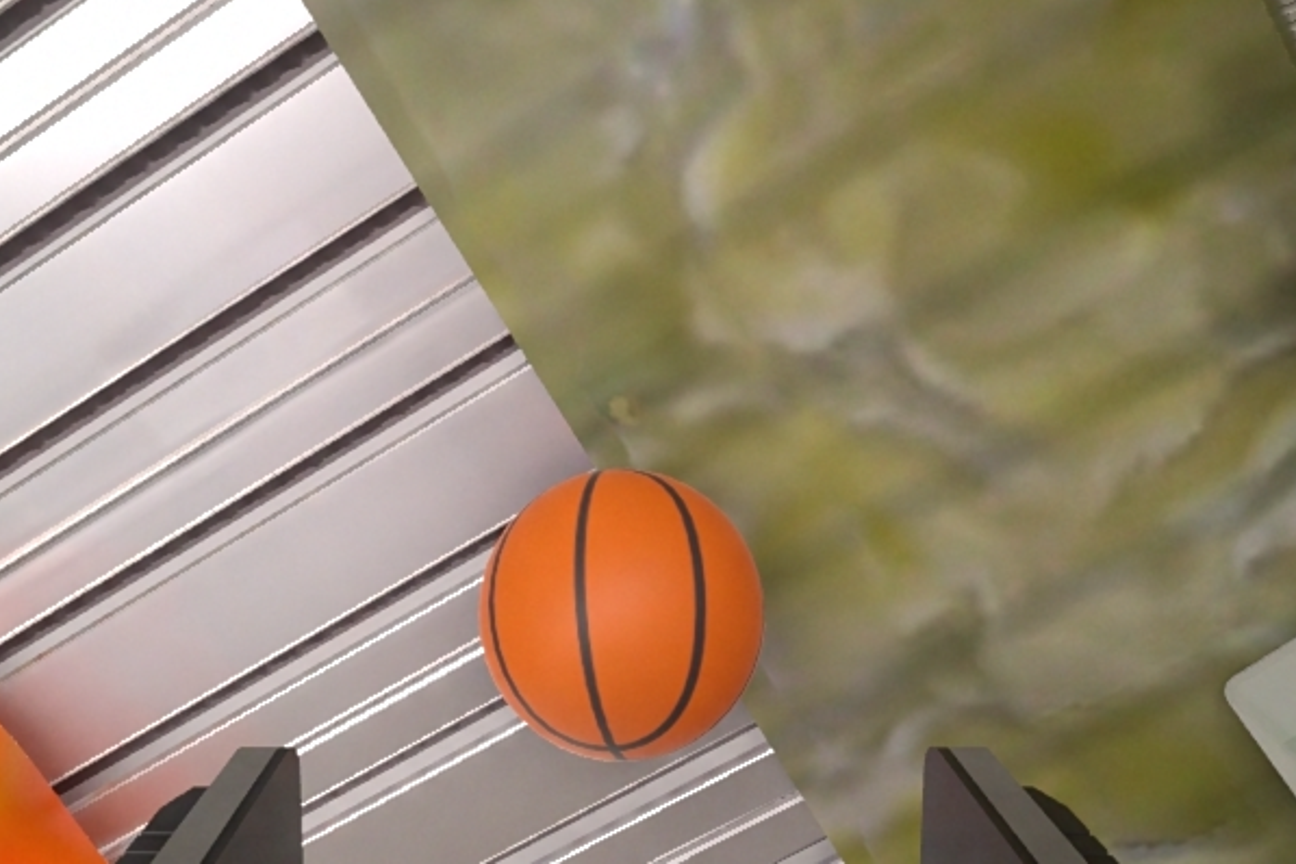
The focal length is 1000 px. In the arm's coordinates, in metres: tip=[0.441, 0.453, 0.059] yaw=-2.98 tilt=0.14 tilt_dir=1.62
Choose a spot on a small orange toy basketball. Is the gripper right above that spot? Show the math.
Small orange toy basketball: at (634, 576)
Spot straight below the gripper: (609, 620)
Error right in the picture ≈ 0.004 m
Error up in the picture ≈ 0.007 m
Picture right, in the arm's axes = (cos(yaw), sin(yaw)) = (cos(-2.98), sin(-2.98)) = (-0.987, -0.161)
Picture up, in the arm's axes = (-sin(yaw), cos(yaw)) = (0.161, -0.987)
Move = error right · picture right + error up · picture up = 0.004 · (-0.987, -0.161) + 0.007 · (0.161, -0.987) = (-0.003, -0.008) m
Target = tip + move = (0.441, 0.453) + (-0.003, -0.008) = (0.438, 0.445) m
Distance to move = √((-0.003)² + (-0.008)²) = 0.009 m
Lined up (within 0.02 m)? 0.009 < 0.02, so yes
